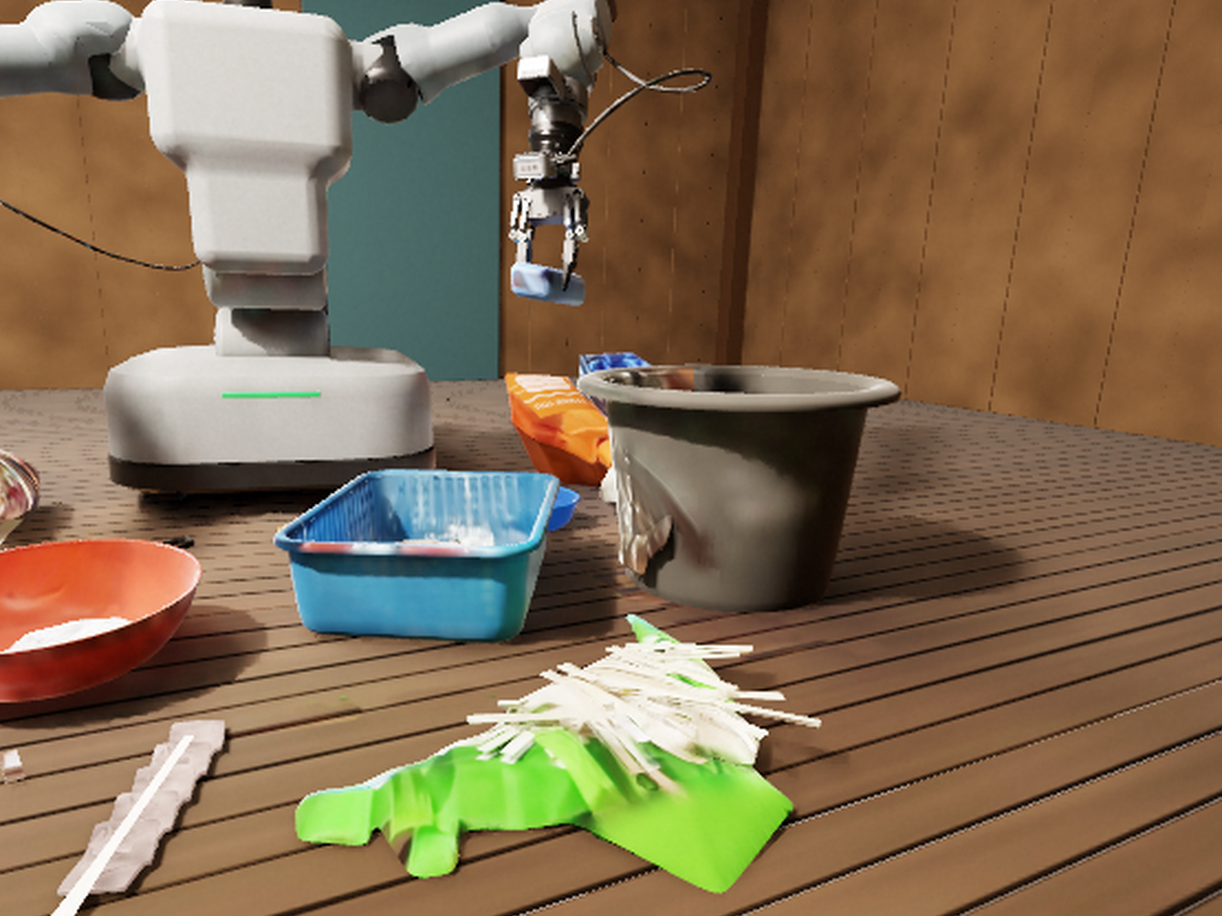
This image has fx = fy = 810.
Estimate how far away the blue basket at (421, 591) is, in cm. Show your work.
Physical size ≈ 31.1 cm
Opposite edges: (288, 553), (543, 558)
Apparent size = √((543 − 288)² + (558 − 553)²) = 255 px
Distance = focal length × physical size / apparent size = 810 × 31.1 / 255 = 98.8 cm
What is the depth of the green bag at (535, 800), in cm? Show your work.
Physical size ≈ 35.5 cm
Opposite edges: (332, 790), (790, 814)
Apparent size = √((790 − 332)² + (814 − 790)²) = 459 px
Distance = focal length × physical size / apparent size = 810 × 35.5 / 459 = 62.6 cm
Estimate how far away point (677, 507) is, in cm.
102.5
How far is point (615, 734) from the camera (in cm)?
70.4
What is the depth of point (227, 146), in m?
1.243
